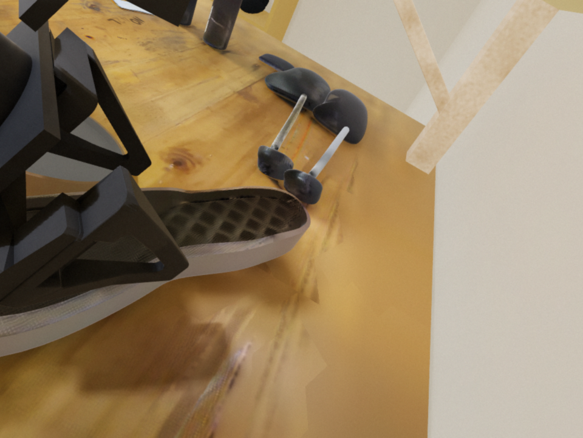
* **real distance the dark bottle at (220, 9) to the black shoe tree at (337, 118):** 9.3 in
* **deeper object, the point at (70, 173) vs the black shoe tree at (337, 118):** the black shoe tree at (337, 118)
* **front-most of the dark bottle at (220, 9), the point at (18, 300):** the point at (18, 300)
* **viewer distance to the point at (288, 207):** 13.3 in
